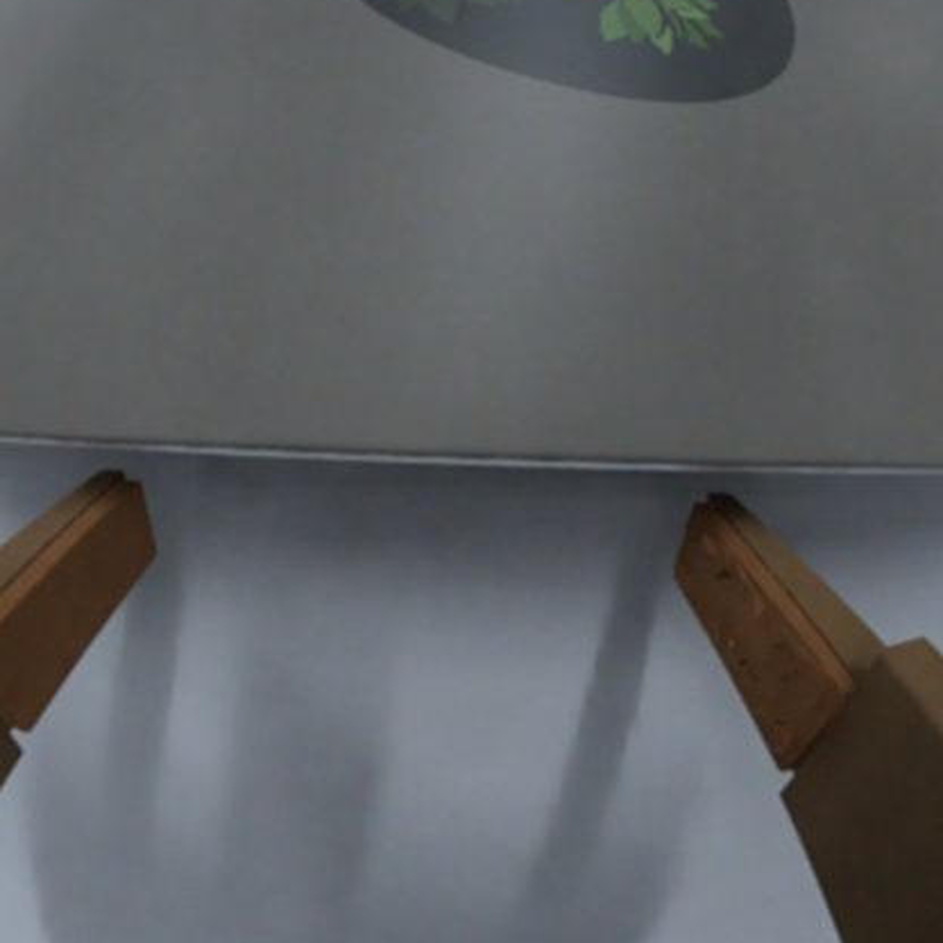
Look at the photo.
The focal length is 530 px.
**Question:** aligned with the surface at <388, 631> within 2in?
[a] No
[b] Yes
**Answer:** [b] Yes

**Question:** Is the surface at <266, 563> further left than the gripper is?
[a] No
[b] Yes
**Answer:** [b] Yes

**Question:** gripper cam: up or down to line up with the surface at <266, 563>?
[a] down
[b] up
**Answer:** [a] down

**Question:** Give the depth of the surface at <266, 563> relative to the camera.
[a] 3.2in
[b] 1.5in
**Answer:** [a] 3.2in

